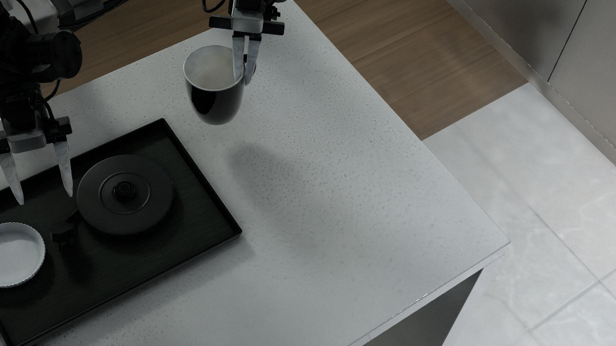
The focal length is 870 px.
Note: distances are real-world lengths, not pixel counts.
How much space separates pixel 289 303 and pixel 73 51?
453 millimetres

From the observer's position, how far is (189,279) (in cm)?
123.8

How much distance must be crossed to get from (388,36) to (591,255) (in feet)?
2.96

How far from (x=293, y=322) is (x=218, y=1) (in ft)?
5.59

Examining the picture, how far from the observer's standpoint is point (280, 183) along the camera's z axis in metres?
1.34

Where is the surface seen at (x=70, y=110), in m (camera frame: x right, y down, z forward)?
(-0.378, -0.099, 1.385)

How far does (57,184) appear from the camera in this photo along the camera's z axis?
4.271 ft

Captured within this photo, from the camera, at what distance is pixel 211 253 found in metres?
1.26

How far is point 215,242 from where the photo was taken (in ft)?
4.16

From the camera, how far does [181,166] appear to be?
1339mm

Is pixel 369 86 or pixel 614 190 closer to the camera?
pixel 369 86

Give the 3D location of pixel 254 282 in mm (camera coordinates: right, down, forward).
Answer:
(-77, 157, 1244)

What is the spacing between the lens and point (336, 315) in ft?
4.03

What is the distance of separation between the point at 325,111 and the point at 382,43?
1306 millimetres

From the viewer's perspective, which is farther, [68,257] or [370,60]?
[370,60]

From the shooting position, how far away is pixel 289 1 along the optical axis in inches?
61.41

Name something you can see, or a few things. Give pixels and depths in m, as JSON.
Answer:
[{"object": "black cup", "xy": [207, 90], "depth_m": 1.248}]

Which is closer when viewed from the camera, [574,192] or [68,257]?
[68,257]
